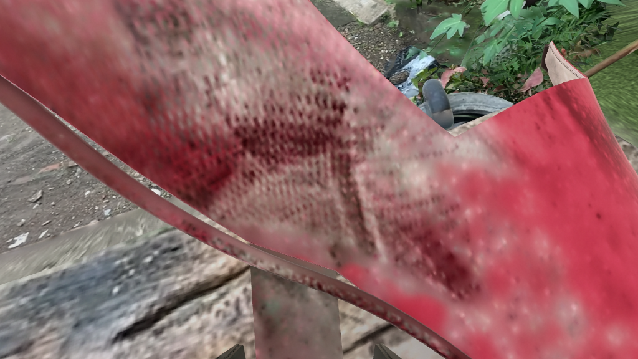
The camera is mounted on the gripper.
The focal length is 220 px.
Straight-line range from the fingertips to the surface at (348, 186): 66 mm.
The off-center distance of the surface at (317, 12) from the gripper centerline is 4 mm to the right.
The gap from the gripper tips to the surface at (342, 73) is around 103 mm.
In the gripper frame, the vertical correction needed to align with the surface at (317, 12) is 120 mm up.
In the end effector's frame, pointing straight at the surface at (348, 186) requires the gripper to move up.
